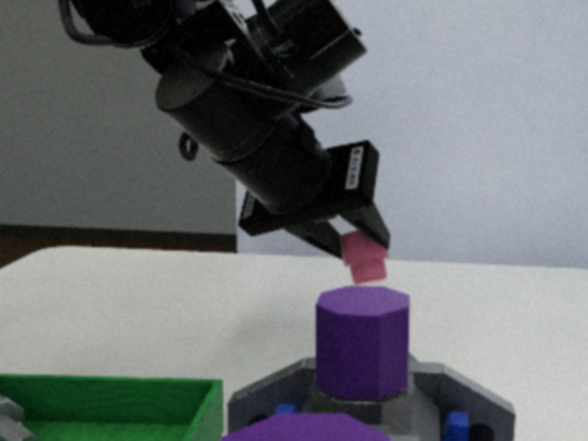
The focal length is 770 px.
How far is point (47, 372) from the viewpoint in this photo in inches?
21.54

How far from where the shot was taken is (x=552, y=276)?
2.487ft

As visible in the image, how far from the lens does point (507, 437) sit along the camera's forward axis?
238mm

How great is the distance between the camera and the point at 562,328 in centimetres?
61.1

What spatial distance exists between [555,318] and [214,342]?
0.284m

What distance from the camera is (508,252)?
2.637 ft

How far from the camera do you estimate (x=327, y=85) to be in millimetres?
579

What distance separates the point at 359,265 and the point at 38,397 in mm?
243

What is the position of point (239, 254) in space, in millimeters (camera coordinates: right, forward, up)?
(-56, 847, -37)

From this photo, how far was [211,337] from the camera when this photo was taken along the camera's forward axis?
1.984 ft

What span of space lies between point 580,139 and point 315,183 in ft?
1.210

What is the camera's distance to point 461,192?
804 mm

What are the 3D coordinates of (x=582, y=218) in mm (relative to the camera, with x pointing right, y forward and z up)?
(302, 777, 3)

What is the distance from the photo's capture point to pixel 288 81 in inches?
18.53

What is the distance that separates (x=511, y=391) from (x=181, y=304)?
0.306 metres

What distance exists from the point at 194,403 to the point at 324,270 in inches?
13.81

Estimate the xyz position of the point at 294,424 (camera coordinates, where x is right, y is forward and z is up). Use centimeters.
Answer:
(0.0, 10.7, -2.8)

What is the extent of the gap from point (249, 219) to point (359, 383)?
0.390 m
